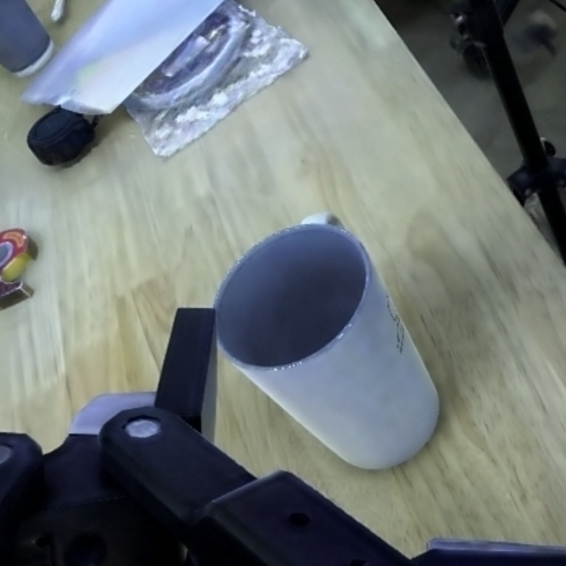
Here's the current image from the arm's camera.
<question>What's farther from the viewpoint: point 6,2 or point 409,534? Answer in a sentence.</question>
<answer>Point 6,2 lies farther out.</answer>
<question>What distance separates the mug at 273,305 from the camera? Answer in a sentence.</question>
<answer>It's roughly 18.2 in from the lens.</answer>
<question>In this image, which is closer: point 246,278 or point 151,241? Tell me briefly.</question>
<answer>Going with point 246,278.</answer>
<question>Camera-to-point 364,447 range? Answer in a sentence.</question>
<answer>The depth is 18.0 in.</answer>
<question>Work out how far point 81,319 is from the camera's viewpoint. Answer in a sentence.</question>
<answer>I'd estimate 26.5 in.</answer>
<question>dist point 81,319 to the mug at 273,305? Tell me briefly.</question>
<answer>Looks like 10.3 in.</answer>
